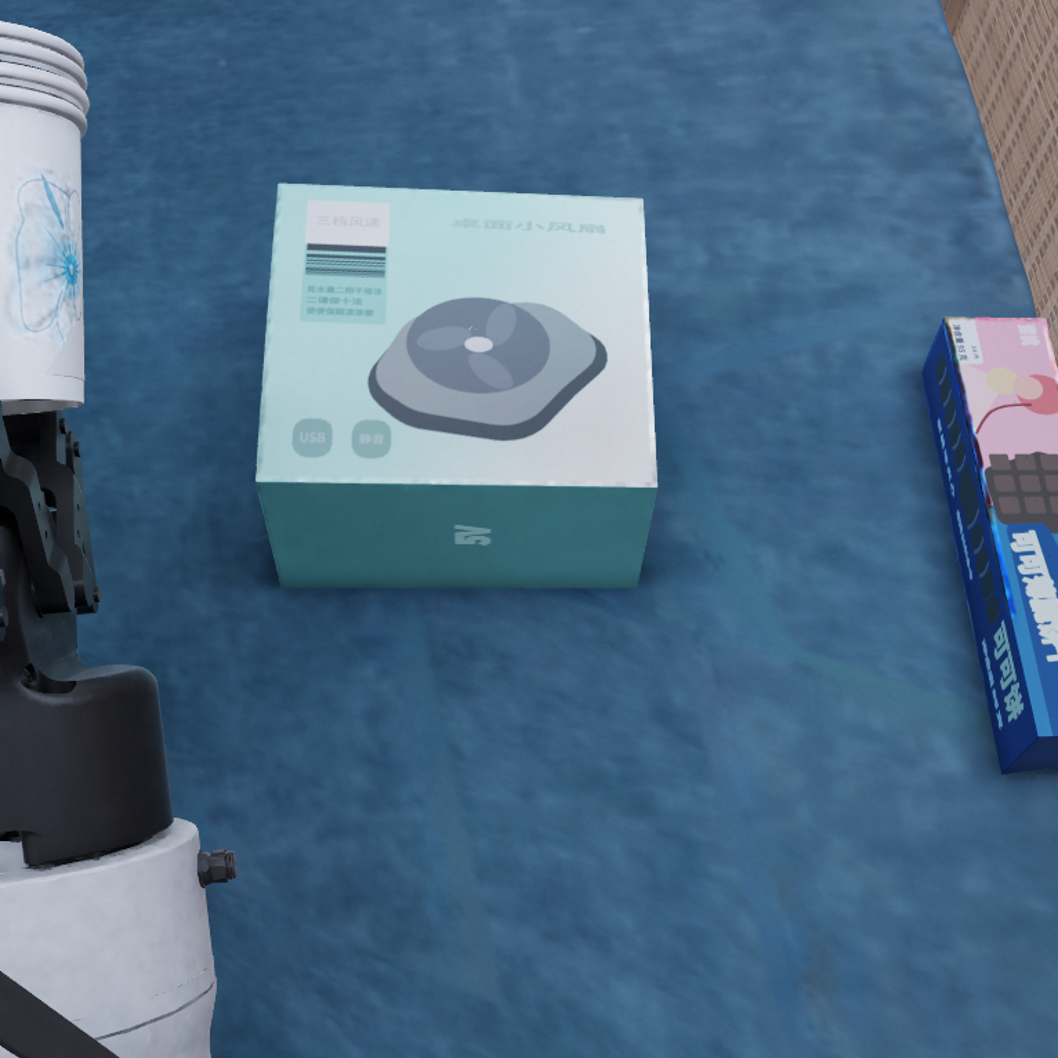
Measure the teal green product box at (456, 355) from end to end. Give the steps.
Physical span ≈ 18.3 cm
Endpoints: (456, 190), (456, 588)
Span in pixels = 588 − 190 = 398 px
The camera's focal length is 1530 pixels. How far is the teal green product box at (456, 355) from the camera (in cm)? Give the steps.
Distance from the camera = focal length × physical span ÷ span in pixels = 1530 × 18.3 ÷ 398 = 70.3 cm
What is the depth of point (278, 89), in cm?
83.9
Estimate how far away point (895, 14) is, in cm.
92.9
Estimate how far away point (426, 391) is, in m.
0.655
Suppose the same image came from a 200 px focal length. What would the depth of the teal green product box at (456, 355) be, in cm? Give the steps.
Distance from the camera = focal length × physical span ÷ span in pixels = 200 × 18.3 ÷ 398 = 9.2 cm
